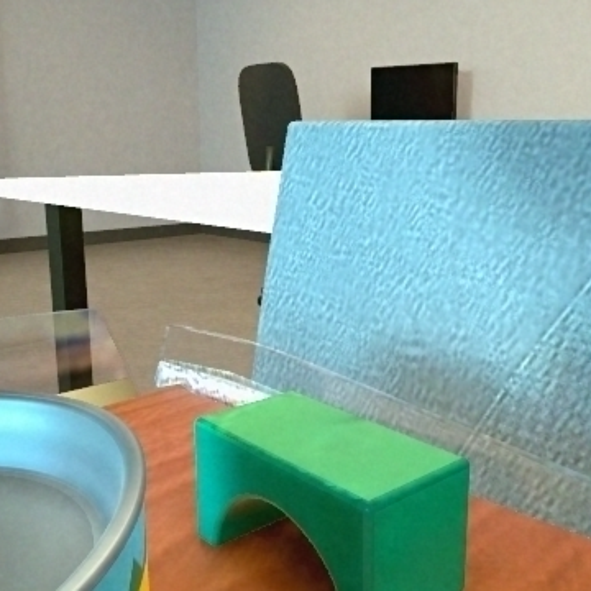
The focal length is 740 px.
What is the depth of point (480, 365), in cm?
38.3
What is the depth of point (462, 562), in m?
0.156
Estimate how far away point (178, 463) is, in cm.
22.1
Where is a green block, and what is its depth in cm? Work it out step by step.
Position in the image: (278, 444)
Endpoints: (195, 447), (465, 544)
Size in pixels = √((465 - 195)² + (544 - 447)²) = 287 px
Physical size ≈ 6.5 cm
Distance from the camera = focal length × physical size / size in pixels = 740 × 6.5 / 287 = 16.8 cm
